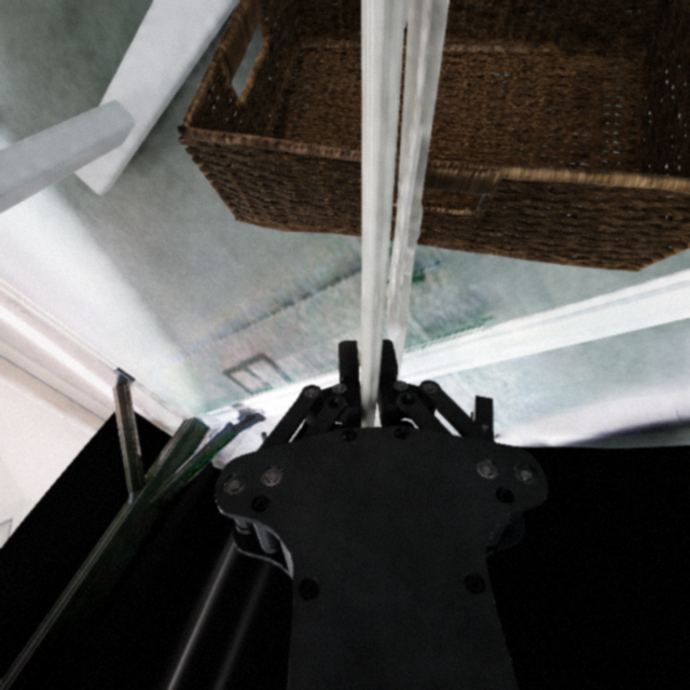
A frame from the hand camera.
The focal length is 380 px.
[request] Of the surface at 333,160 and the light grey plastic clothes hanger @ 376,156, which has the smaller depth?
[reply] the light grey plastic clothes hanger @ 376,156
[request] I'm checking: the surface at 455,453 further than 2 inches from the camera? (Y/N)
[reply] Y
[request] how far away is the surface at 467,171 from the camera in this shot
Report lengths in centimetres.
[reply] 22.5 centimetres
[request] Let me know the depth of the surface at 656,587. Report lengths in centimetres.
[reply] 60.8 centimetres
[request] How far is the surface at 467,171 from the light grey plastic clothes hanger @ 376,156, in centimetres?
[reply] 18.3 centimetres
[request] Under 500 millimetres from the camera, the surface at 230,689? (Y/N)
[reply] N
